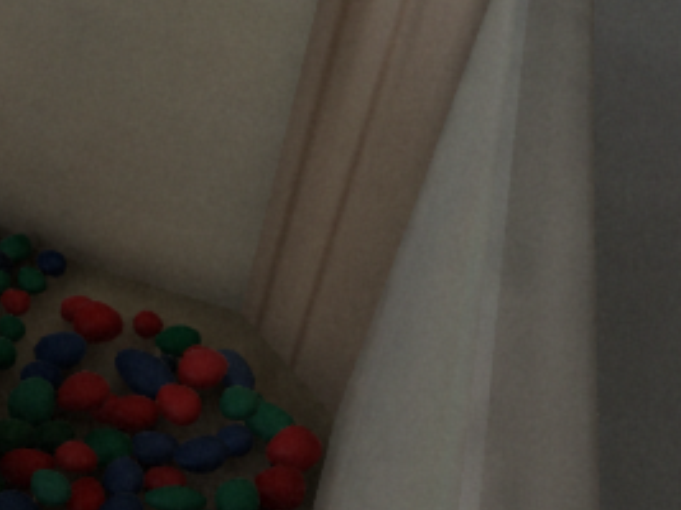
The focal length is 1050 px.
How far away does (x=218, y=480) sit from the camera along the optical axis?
106 mm

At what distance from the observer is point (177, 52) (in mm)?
107

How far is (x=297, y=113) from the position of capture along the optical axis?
10.8 cm

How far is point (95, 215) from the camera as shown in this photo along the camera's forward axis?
0.12 meters

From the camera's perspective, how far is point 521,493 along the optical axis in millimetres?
35

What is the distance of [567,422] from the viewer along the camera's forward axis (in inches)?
1.49

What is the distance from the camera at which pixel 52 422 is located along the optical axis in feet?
0.34

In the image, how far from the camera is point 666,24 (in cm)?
23.4

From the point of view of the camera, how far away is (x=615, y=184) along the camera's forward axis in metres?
0.18

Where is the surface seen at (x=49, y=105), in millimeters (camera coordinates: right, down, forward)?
(-32, -16, 113)

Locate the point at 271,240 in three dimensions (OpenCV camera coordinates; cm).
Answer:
(-0.8, -0.1, 11.7)
